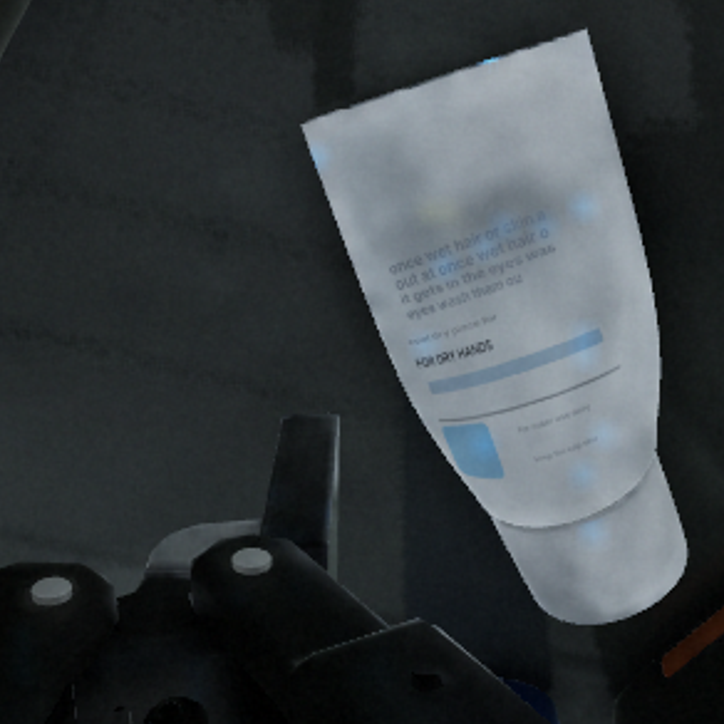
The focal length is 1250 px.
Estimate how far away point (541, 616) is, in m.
0.259
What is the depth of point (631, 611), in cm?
20.5
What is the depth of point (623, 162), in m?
0.190
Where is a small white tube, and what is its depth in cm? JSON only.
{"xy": [477, 340], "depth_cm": 19.3}
